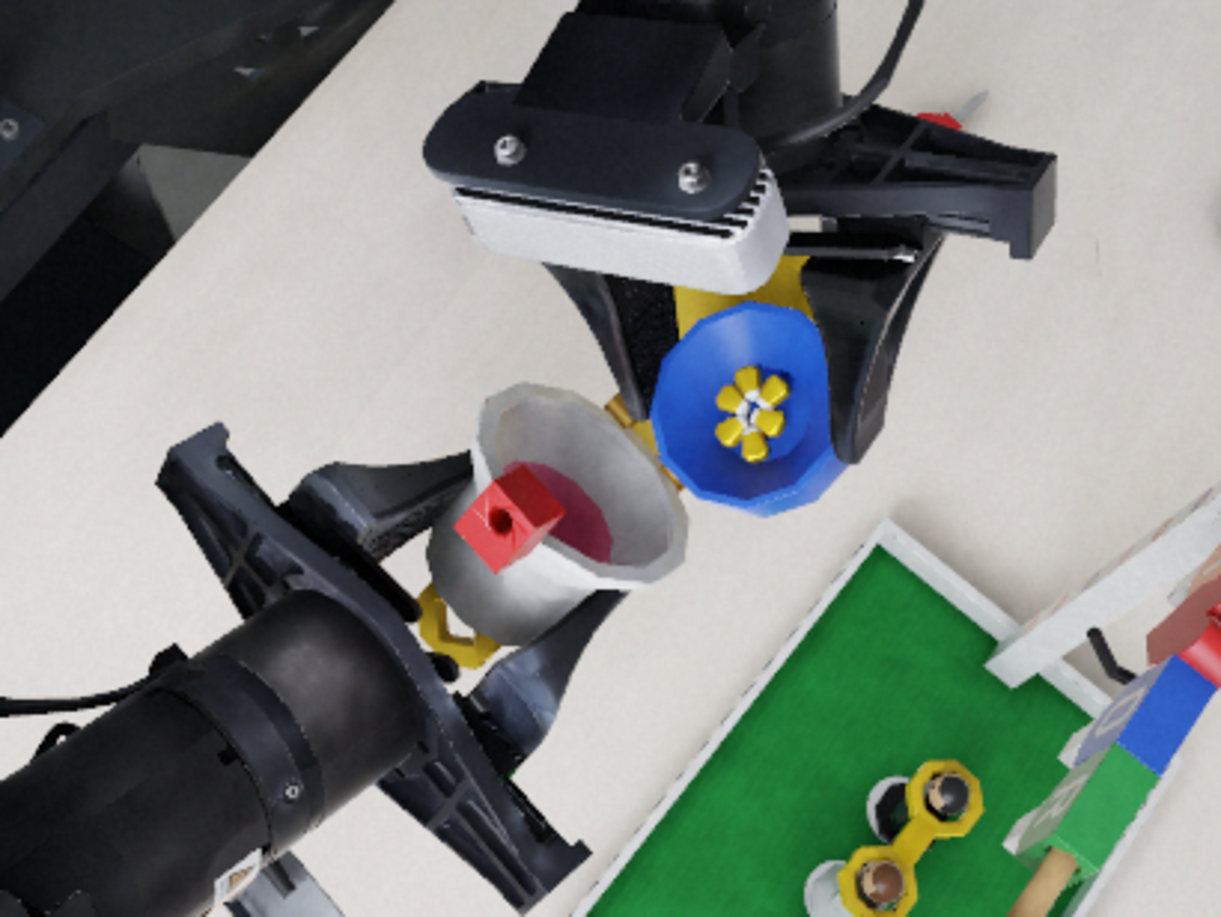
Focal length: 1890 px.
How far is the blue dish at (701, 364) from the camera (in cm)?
53.7
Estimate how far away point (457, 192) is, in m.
0.419
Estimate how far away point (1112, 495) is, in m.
0.876
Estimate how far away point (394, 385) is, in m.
0.835
